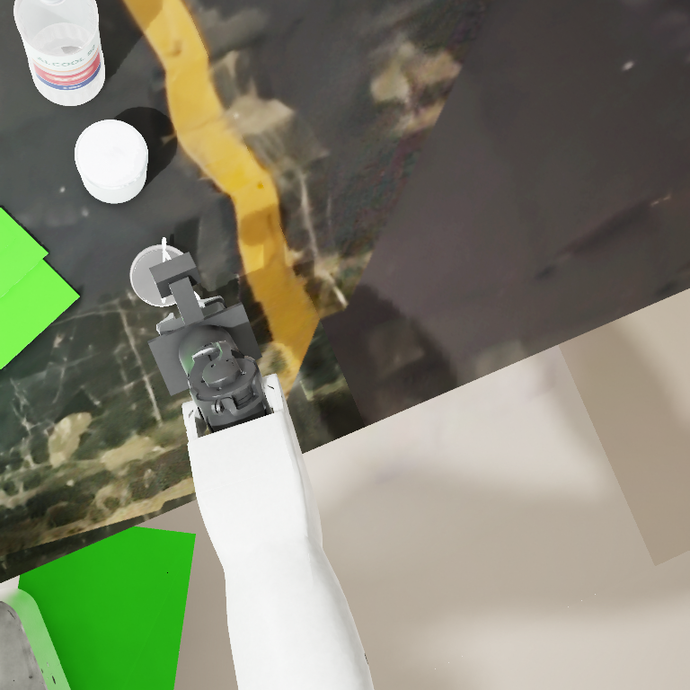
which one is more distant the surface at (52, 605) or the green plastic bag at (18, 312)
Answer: surface at (52, 605)
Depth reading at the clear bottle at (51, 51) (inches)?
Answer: 46.9
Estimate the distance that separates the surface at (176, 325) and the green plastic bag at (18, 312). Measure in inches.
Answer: 9.2
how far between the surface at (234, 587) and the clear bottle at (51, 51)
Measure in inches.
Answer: 23.1
